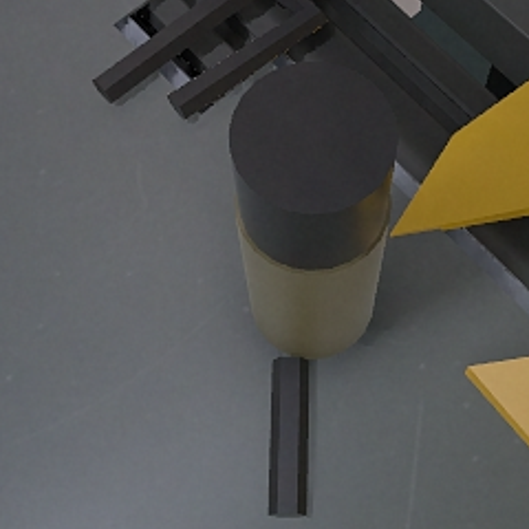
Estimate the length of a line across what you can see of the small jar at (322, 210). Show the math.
Real size ≈ 3.2 cm
Opposite edges: (236, 210), (390, 210)
Apparent size = 390 − 236 = 154 px
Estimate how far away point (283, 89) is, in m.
0.202
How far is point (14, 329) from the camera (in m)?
0.290
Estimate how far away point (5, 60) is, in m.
0.320
